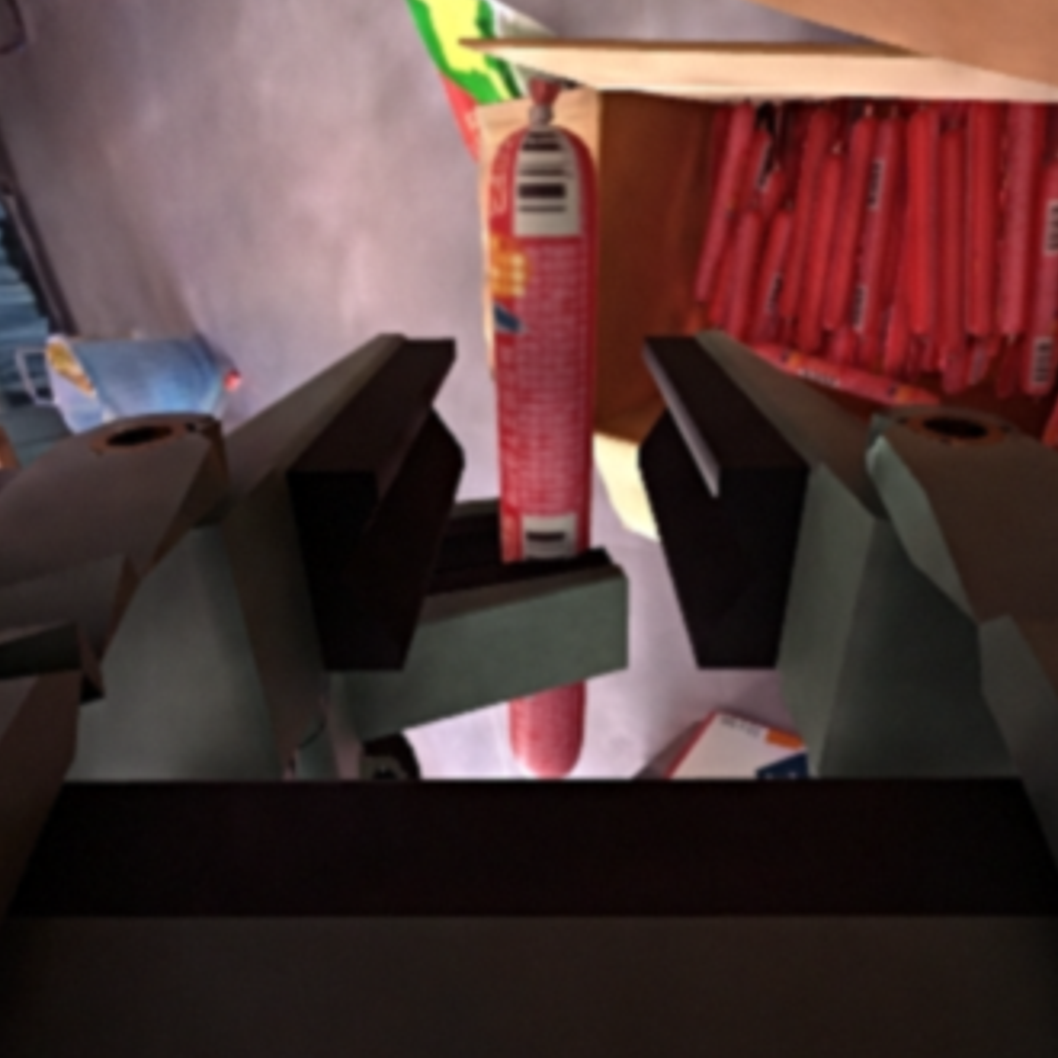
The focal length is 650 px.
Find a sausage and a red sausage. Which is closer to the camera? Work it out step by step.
Sausage: pixel (928, 136), depth ≈ 40.4 cm
Red sausage: pixel (520, 232), depth ≈ 10.0 cm
Depths: 10.0 < 40.4
Closer: red sausage
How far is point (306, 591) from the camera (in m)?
0.058
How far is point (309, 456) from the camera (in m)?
0.057
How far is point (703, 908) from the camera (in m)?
0.020
